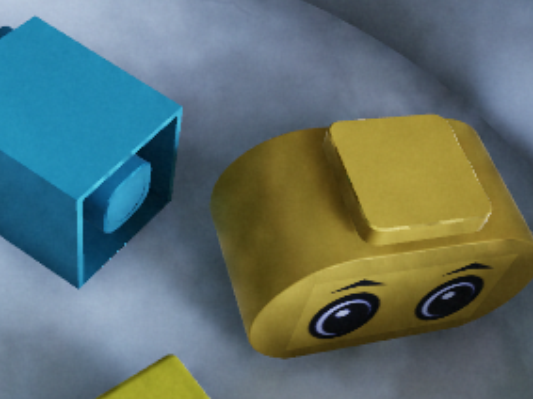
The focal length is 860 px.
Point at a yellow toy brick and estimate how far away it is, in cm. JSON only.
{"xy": [334, 249], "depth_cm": 15.7}
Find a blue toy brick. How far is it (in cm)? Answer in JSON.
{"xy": [12, 138], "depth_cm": 16.2}
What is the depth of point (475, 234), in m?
0.167
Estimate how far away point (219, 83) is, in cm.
22.8
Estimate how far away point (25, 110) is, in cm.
16.7
